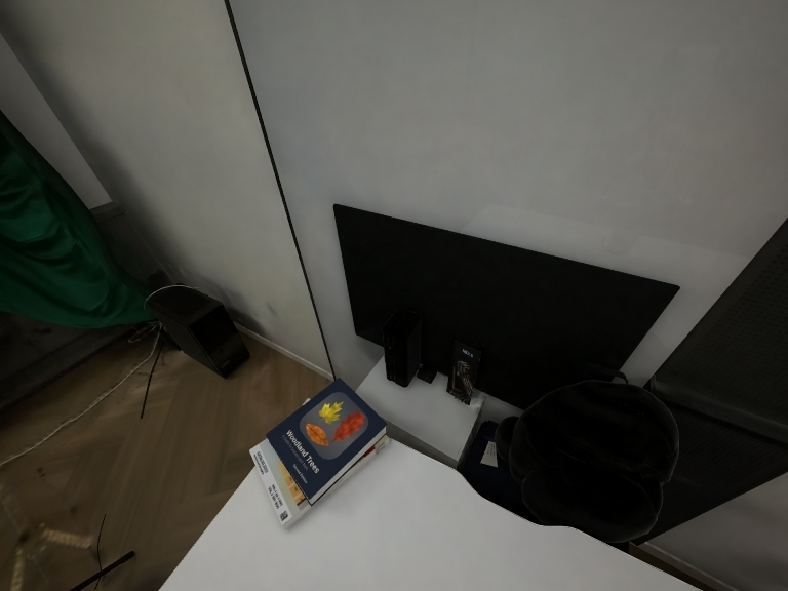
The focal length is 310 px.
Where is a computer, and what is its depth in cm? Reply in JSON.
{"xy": [213, 326], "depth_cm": 165.1}
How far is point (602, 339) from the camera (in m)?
0.746
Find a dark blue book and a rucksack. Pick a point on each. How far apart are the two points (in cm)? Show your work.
Dark blue book: at (311, 463), depth ≈ 71.7 cm
Rucksack: at (629, 435), depth ≈ 66.0 cm
Gap in the image plane ≈ 70.4 cm
Depth gap = 71.7 − 66.0 = 5.7 cm
Distance = √(gap in the image plane² + depth gap²) = √(70.4² + 5.7²) = 70.6 cm
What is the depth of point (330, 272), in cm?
118.3
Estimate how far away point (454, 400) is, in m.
1.101
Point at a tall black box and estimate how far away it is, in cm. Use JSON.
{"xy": [404, 352], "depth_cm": 100.5}
